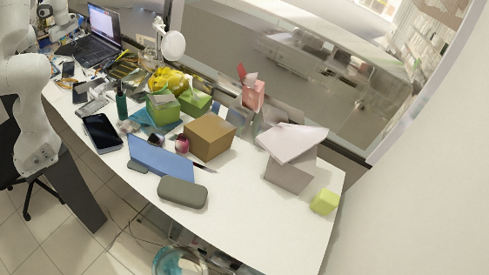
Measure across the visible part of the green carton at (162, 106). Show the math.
Real span: about 14.2 cm
Edges: (154, 92), (171, 122)
Span in the image = sqrt((171 - 154)^2 + (122 - 92)^2) = 34 px
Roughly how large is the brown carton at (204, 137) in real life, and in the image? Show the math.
Real span: about 17.2 cm
Edges: (188, 147), (229, 122)
Span in the image = sqrt((229 - 188)^2 + (147 - 122)^2) = 48 px
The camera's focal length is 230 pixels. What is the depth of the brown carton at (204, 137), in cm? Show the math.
Distance = focal length * real span / span in the image = 230 * 17.2 / 48 = 82.4 cm
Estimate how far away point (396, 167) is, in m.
0.660
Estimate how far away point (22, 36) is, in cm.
42.3
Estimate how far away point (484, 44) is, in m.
0.364
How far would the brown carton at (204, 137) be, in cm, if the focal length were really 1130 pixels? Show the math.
Distance = focal length * real span / span in the image = 1130 * 17.2 / 48 = 404.9 cm
